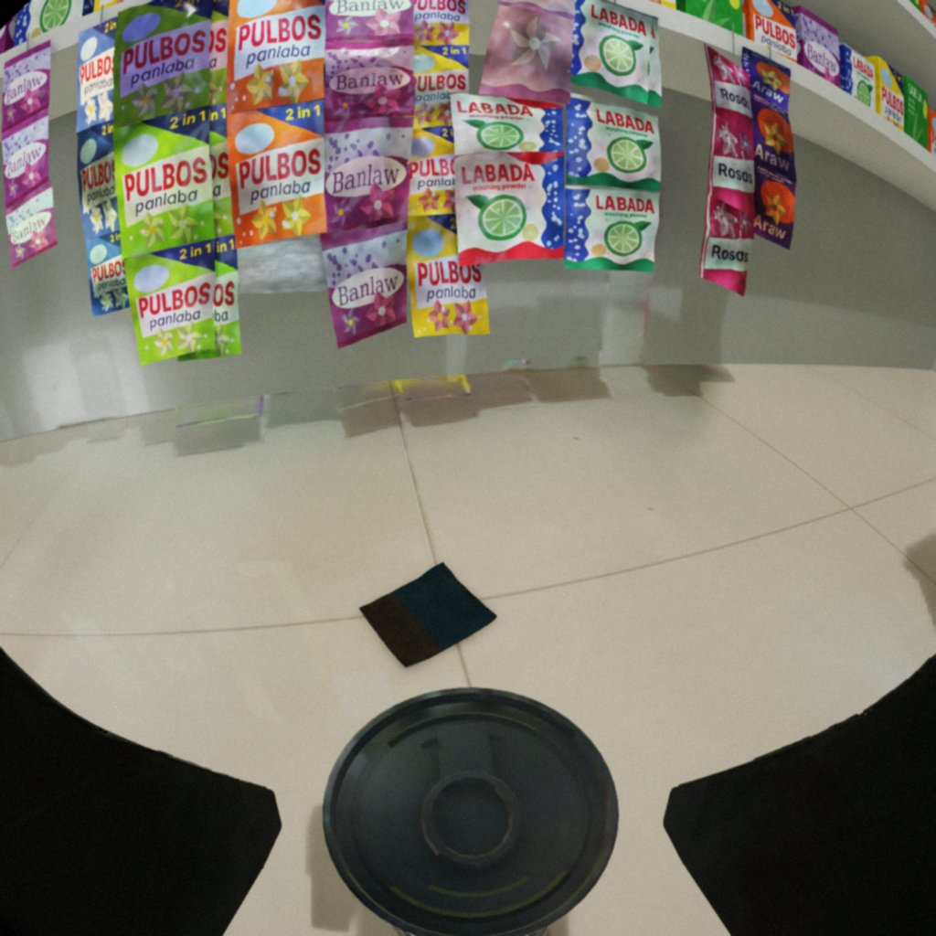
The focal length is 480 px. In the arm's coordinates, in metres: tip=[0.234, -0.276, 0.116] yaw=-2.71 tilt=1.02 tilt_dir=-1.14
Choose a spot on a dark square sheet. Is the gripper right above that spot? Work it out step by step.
Dark square sheet: pixel (441, 606)
Going straight down, the gripper lands at: (470, 860)
Error right in the picture ≈ -0.024 m
Error up in the picture ≈ 0.259 m
Picture right, in the arm's axes = (cos(yaw), sin(yaw)) = (cos(-2.71), sin(-2.71)) = (-0.908, -0.418)
Picture up, in the arm's axes = (-sin(yaw), cos(yaw)) = (0.418, -0.908)
Move = error right · picture right + error up · picture up = -0.024 · (-0.908, -0.418) + 0.259 · (0.418, -0.908) = (0.130, -0.225) m
Target = tip + move = (0.234, -0.276) + (0.130, -0.225) = (0.364, -0.501) m
Length of the move = √(0.130² + (-0.225)²) = 0.260 m
Lined up (within 0.02 m)? 0.260 ≥ 0.02, so no
